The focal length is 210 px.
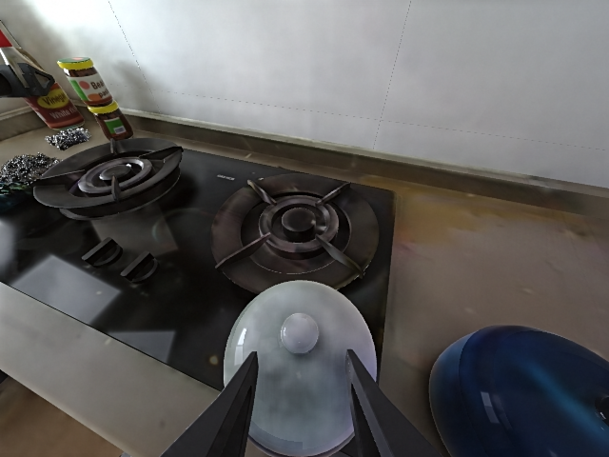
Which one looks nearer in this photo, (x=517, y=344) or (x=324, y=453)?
(x=324, y=453)

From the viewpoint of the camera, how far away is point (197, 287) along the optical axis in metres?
0.30

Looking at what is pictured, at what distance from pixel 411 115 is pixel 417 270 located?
29.2cm

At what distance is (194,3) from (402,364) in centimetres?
67.7

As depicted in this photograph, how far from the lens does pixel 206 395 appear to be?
0.22 meters

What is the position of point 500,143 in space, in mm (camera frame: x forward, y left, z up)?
(386, -357, 156)

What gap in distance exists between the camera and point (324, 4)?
1.108ft

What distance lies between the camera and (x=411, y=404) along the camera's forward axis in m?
0.22

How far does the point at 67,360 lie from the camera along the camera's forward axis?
245 mm

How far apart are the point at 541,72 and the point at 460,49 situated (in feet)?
0.40

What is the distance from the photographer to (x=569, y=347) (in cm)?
15.9

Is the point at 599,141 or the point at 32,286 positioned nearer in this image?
the point at 32,286

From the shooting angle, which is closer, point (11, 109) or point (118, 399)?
point (118, 399)

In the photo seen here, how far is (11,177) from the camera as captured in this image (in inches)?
17.80

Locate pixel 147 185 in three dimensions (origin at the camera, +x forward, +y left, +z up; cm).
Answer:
(38.6, 28.8, 7.9)

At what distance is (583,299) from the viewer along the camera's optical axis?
294 mm

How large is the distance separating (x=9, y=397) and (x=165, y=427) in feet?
4.08
